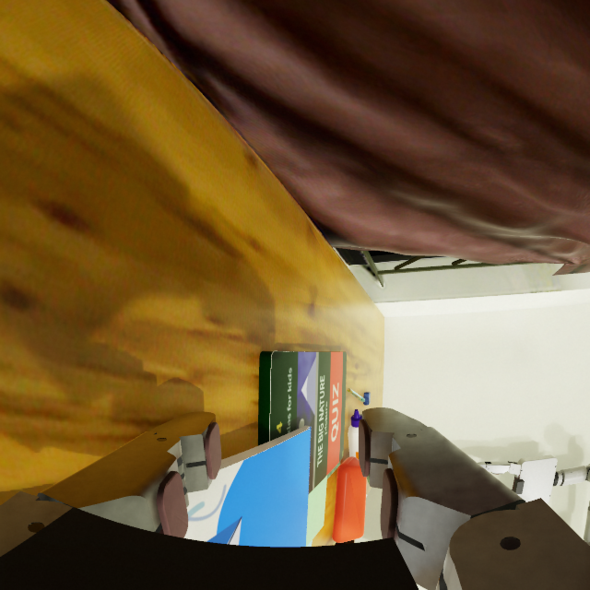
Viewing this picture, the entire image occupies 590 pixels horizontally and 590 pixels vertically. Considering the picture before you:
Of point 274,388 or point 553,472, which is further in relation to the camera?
point 553,472

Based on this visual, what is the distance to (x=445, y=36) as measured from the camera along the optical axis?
0.106m

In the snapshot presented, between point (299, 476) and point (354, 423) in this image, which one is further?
point (354, 423)

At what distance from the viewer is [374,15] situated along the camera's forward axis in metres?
0.110

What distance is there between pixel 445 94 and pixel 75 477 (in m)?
0.282

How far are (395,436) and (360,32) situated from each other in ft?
0.746

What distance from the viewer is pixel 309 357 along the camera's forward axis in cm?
31.9

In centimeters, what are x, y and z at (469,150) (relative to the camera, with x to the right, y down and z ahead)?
(15.5, -12.8, 20.6)

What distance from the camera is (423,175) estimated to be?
25.5cm

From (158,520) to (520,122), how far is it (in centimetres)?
30.7

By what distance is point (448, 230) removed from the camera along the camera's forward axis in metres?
0.397

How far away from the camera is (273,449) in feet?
0.699

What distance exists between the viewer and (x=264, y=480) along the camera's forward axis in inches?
7.77

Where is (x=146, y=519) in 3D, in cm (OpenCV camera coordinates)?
(-4.6, 7.0, 6.4)

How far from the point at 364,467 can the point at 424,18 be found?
249mm

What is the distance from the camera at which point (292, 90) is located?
19.3 cm

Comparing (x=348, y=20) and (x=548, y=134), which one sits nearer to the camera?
(x=348, y=20)
